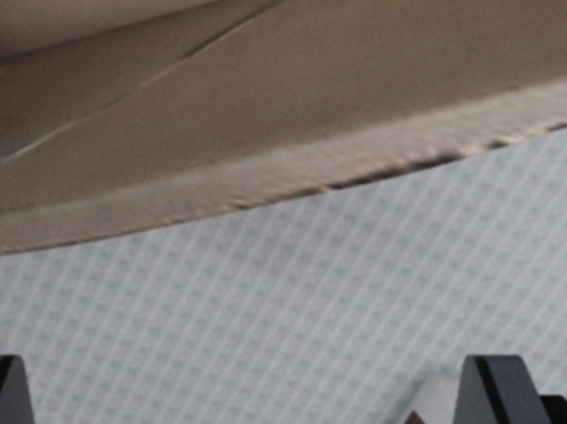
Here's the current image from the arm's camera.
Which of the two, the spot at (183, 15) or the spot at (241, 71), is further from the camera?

the spot at (183, 15)

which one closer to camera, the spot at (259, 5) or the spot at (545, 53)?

the spot at (545, 53)

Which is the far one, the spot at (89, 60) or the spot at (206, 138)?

the spot at (89, 60)

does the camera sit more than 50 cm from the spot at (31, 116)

no

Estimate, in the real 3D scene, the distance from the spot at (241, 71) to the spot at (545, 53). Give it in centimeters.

roughly 7 cm

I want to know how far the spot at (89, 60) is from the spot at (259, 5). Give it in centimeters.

roughly 6 cm

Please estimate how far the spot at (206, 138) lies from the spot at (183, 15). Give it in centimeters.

roughly 9 cm

